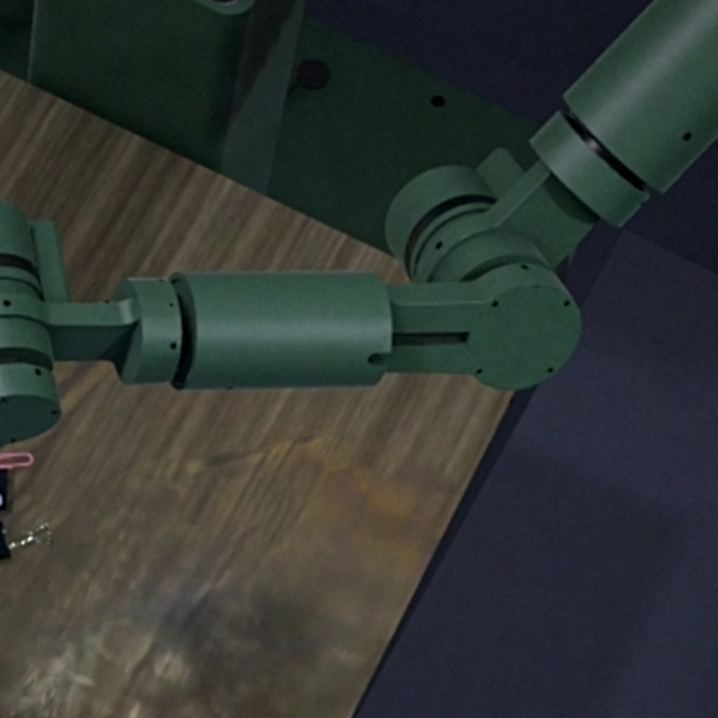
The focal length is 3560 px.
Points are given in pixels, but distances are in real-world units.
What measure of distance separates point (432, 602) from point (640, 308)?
30.9 cm

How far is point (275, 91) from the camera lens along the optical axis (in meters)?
2.476

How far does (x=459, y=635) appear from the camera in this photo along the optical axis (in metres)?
2.562

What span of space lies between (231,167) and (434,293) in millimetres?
553

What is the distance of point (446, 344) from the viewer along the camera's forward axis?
192.4cm

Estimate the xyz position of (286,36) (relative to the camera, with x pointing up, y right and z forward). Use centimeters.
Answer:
(21.7, -4.9, 242.0)

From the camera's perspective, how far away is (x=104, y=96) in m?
2.377

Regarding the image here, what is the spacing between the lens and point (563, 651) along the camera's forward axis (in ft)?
8.420

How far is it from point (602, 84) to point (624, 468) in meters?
0.755

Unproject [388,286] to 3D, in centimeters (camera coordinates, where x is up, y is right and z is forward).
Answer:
(3.9, 1.6, 191.3)

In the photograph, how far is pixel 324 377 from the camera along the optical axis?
1.886m

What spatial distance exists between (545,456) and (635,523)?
0.276ft

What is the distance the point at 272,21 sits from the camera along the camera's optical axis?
2.344m

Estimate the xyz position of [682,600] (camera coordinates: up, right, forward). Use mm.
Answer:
(-177, 237, 2601)

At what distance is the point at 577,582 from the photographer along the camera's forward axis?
102.24 inches

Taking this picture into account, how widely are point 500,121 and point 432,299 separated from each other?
100.4 cm

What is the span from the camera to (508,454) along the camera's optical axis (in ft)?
8.674

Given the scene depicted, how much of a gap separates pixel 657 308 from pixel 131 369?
3.076ft
